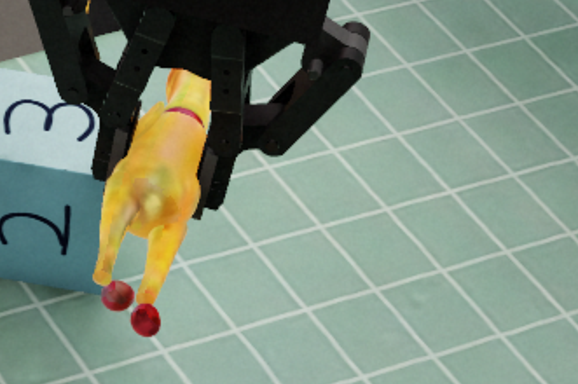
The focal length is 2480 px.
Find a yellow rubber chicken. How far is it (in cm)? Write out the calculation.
Position in the image: (158, 189)
Opposite edges: (104, 185), (193, 212)
Size in pixels = √((193 - 104)² + (212 - 185)²) = 93 px
True size ≈ 3.7 cm
Distance = focal length × true size / size in pixels = 2480 × 3.7 / 93 = 98.7 cm
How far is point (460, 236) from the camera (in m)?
1.203
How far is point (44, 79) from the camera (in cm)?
114.0
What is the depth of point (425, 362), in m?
1.132
